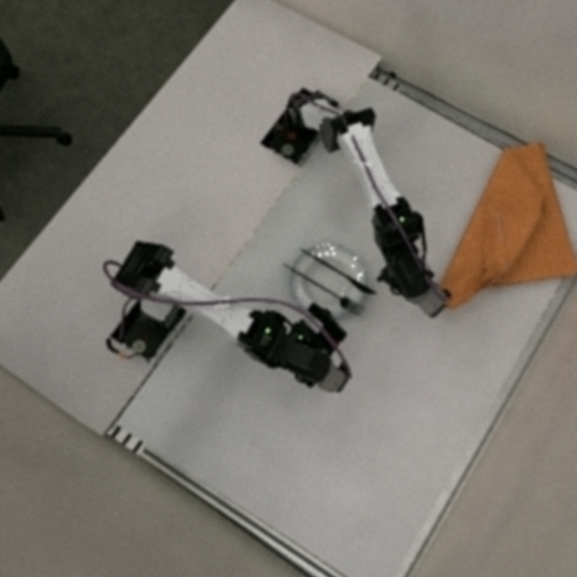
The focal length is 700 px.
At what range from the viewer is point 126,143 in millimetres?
1786

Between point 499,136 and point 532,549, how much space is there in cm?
122.8

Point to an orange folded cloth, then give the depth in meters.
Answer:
[518, 213], 1.686 meters

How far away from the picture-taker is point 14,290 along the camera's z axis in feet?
5.487

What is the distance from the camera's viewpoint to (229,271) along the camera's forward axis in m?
1.685

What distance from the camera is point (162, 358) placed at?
162.4 cm

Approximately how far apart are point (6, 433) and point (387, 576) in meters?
0.823

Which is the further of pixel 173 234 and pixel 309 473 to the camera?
pixel 173 234

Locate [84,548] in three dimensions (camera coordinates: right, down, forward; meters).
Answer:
(-0.297, 0.379, 1.034)

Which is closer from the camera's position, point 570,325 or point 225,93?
point 570,325

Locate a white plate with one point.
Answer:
(354, 267)

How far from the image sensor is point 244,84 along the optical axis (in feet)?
6.022

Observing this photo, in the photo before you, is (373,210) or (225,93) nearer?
(373,210)

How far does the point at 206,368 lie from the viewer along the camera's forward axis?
1615 mm

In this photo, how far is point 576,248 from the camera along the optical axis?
66.65 inches

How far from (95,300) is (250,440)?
49.2cm

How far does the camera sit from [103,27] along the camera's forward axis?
9.188 ft

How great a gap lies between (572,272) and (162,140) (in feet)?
3.500

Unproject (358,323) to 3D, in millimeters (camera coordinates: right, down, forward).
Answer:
(165, 82, 1643)
